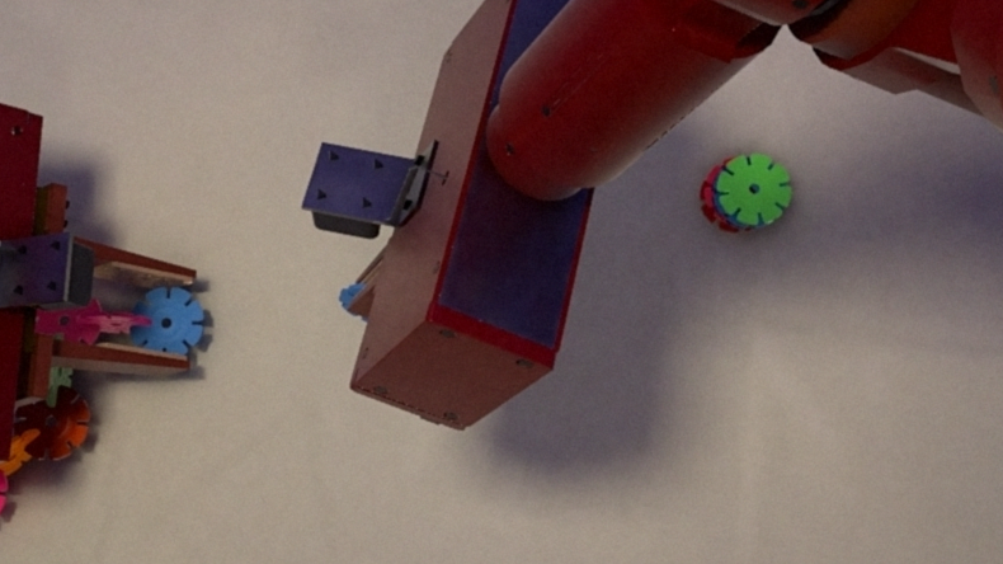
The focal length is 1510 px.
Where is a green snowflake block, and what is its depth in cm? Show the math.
Location: (738, 167)
Edge pixels: (750, 155), (757, 223)
Apparent size = sqrt((757 - 750)^2 + (223 - 155)^2) = 68 px
True size: about 3.2 cm
Distance from the camera = focal length * true size / apparent size = 1510 * 3.2 / 68 = 71.1 cm
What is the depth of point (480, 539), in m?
0.649
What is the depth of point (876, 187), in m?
0.687
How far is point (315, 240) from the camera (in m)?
0.688
